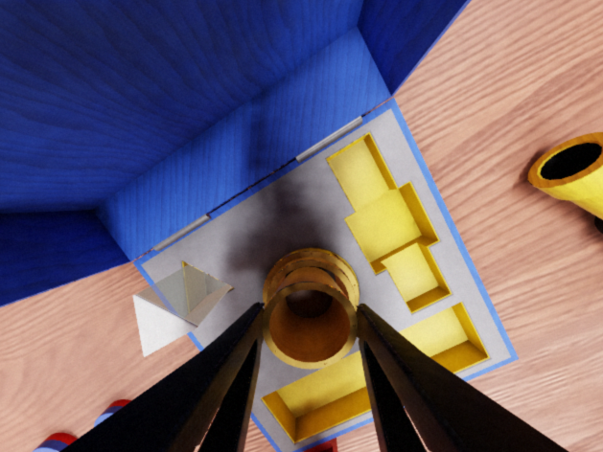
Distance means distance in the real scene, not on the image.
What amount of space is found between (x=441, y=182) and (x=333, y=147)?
0.085 m

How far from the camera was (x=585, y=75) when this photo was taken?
4.50 inches

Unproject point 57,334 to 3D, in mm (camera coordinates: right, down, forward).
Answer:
(-208, 93, 157)

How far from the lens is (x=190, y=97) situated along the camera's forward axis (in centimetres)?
7.5

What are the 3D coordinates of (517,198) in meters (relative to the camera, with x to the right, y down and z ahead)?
(0.151, -0.019, 0.127)

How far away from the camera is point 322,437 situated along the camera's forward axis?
0.131m

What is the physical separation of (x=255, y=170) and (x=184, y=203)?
45 millimetres

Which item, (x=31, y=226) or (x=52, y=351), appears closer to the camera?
(x=31, y=226)

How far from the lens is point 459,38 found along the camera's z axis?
114 millimetres

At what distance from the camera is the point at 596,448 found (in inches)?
6.13

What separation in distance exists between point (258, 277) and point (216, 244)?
0.106 ft

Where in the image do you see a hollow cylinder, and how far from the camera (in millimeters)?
(306, 334), 98 millimeters

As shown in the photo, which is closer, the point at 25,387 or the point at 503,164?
the point at 503,164

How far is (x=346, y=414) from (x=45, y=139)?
21.4cm

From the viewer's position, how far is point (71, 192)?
87 millimetres

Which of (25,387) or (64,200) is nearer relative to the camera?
(64,200)

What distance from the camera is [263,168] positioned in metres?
0.101

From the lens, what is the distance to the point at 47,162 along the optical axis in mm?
67

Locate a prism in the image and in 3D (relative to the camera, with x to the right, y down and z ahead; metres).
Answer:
(166, 321), at (-0.060, 0.042, 0.081)
